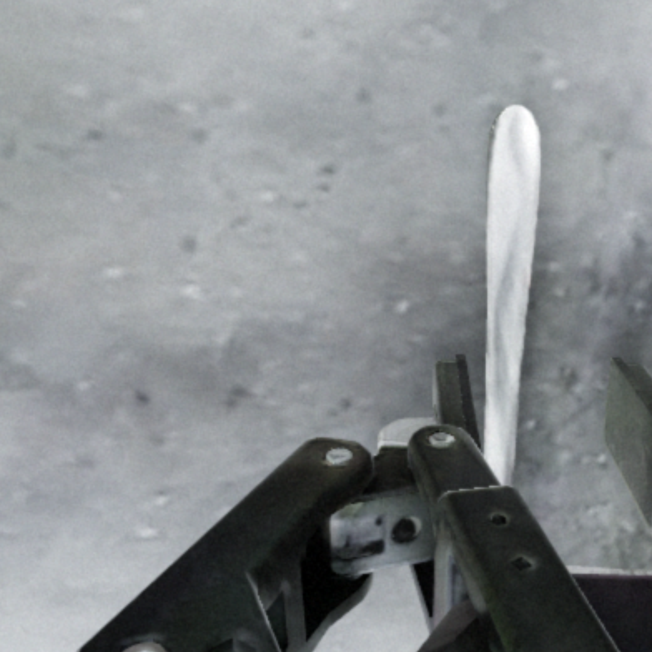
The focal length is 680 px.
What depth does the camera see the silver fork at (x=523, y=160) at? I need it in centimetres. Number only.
15.2
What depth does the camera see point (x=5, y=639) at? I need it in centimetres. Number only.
21.7
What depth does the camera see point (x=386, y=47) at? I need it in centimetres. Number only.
15.0
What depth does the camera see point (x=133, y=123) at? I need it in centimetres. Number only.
16.2
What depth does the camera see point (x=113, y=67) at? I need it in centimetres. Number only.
15.8
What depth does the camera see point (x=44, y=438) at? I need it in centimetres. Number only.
19.3
